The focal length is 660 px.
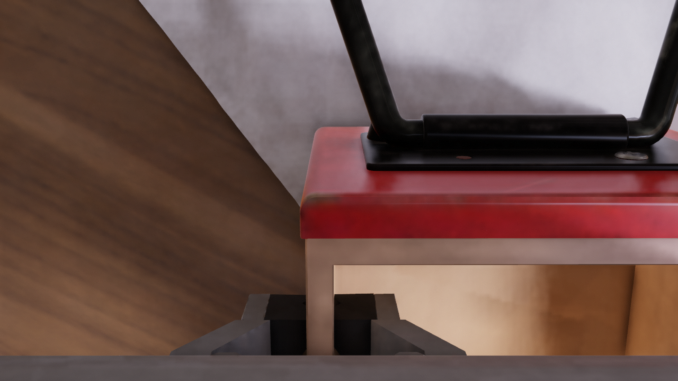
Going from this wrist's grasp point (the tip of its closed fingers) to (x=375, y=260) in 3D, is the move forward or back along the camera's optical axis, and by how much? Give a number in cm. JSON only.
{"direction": "back", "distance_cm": 3.0}

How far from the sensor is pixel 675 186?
13.8 centimetres

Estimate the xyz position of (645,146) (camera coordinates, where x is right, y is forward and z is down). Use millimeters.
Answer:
(80, 172, -11)

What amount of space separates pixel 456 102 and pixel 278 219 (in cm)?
7.9

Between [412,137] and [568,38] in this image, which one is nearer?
[412,137]

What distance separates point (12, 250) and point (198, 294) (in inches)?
2.87

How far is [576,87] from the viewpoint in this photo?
236 mm

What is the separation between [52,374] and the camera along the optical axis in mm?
103

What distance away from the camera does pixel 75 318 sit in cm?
26.1

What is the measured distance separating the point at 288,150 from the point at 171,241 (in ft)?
0.190

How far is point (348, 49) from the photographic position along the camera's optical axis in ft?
0.563

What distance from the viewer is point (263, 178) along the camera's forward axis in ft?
0.813

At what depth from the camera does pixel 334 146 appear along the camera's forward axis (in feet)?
0.598

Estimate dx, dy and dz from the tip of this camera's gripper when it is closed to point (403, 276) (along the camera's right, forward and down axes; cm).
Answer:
(2.6, 6.2, -0.3)

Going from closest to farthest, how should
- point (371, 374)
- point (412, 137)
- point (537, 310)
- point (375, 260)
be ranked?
point (371, 374)
point (375, 260)
point (412, 137)
point (537, 310)

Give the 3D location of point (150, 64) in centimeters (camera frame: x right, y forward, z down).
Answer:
(-6.7, 23.7, -4.5)

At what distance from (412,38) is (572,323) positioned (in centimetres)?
11.4

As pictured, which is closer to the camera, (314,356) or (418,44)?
(314,356)

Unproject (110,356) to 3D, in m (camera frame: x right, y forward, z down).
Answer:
(-0.038, 0.111, 0.028)

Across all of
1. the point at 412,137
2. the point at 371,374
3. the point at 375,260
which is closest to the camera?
the point at 371,374

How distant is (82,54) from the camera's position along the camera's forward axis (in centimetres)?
23.6

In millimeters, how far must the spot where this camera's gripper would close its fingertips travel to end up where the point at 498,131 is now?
65

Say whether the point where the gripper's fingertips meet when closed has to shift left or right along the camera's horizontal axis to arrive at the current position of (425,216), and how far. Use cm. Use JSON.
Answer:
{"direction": "right", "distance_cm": 2.1}

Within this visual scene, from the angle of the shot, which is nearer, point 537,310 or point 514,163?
point 514,163

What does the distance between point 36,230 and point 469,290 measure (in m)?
0.163

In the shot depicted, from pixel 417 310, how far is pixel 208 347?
0.375 ft

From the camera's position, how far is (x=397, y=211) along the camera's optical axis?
13.2cm
